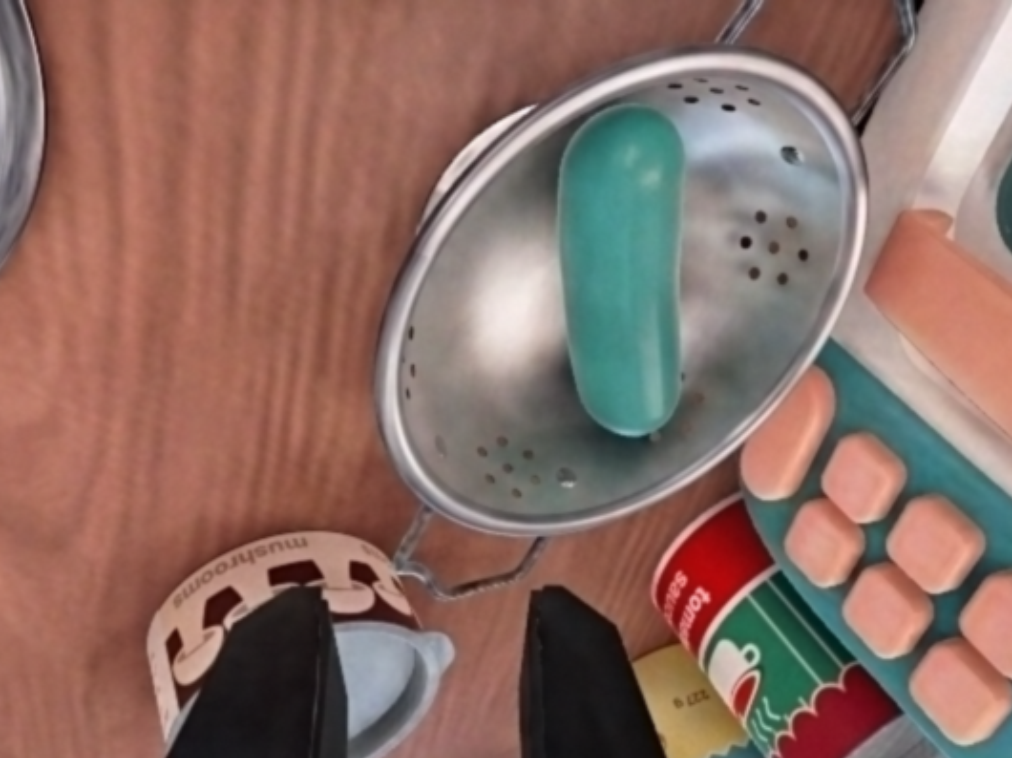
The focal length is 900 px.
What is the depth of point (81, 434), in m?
0.176
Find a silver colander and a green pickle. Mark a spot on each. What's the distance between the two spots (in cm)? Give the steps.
Silver colander: pixel (499, 279), depth ≈ 18.2 cm
Green pickle: pixel (615, 230), depth ≈ 15.5 cm
Difference in the image plane ≈ 2.0 cm
Depth difference = 18.2 − 15.5 = 2.7 cm
Total distance = √(difference in the image plane² + depth difference²) = √(2.0² + 2.7²) = 3.4 cm
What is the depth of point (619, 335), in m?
0.174
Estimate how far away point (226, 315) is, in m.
0.172
